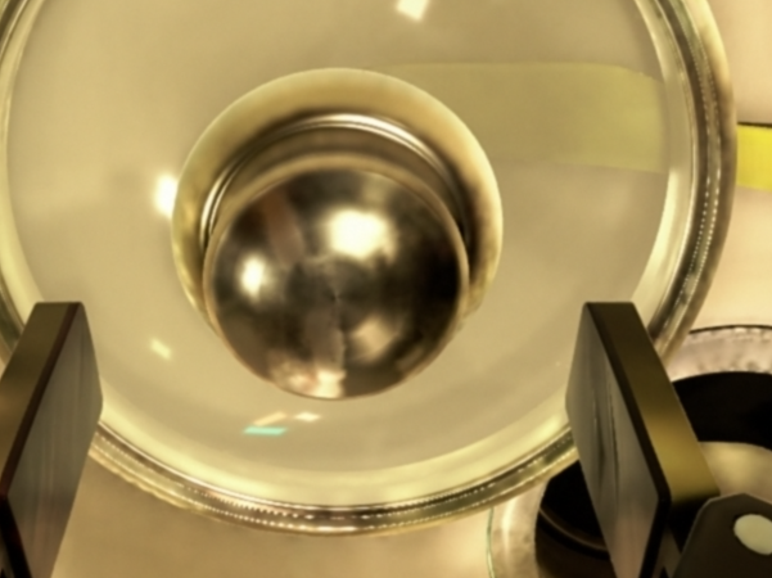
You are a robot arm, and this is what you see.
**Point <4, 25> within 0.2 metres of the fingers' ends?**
yes

